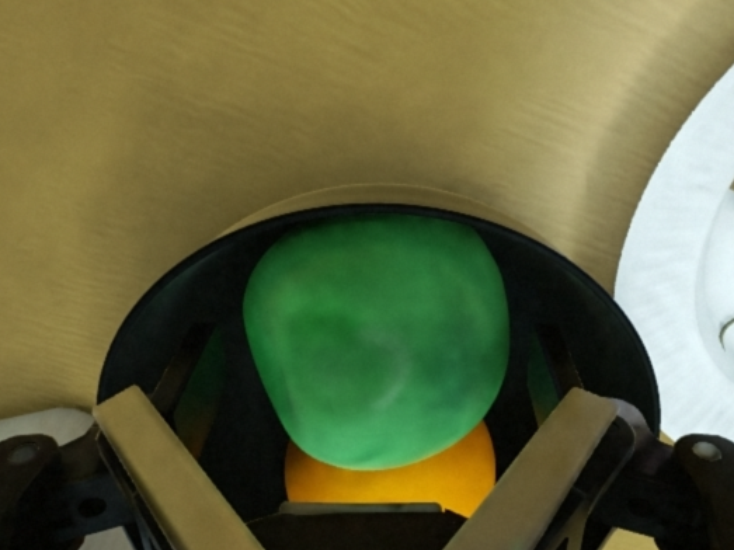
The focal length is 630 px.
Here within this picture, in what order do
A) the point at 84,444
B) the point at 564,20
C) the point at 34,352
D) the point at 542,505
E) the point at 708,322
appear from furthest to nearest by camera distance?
the point at 34,352
the point at 708,322
the point at 564,20
the point at 84,444
the point at 542,505

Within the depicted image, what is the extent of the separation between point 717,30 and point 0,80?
0.234 meters

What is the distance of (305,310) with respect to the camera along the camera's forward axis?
0.154 m

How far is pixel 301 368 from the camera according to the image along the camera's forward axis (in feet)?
0.506

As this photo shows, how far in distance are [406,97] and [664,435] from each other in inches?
7.56

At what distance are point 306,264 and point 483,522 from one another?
7.8cm

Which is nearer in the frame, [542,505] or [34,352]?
[542,505]

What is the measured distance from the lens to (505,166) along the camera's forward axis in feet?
0.720

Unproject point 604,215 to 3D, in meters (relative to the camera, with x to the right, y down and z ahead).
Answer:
(0.088, -0.022, 0.227)

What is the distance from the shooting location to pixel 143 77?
0.211 metres

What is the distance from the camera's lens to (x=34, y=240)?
24.5cm

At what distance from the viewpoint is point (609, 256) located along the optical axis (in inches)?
9.26

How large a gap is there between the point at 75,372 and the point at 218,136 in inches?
4.96

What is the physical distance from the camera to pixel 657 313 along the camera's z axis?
223 millimetres

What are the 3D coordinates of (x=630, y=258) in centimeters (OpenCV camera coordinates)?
(8.9, -0.5, 20.7)

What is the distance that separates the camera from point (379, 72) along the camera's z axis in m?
0.206

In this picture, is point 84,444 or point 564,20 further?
point 564,20

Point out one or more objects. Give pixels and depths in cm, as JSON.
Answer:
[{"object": "green fruit", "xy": [361, 300], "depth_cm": 15.1}]
